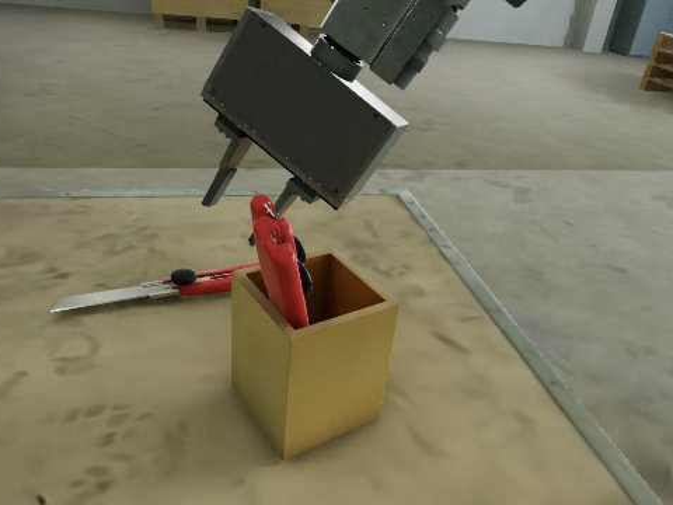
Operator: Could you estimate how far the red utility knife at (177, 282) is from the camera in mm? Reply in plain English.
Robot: Close to 501 mm.
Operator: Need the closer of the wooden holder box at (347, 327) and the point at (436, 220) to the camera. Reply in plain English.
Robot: The wooden holder box at (347, 327) sits closer.
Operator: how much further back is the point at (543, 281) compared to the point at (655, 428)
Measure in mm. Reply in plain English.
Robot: Just about 607 mm.
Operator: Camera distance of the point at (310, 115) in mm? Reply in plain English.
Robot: Its depth is about 445 mm.
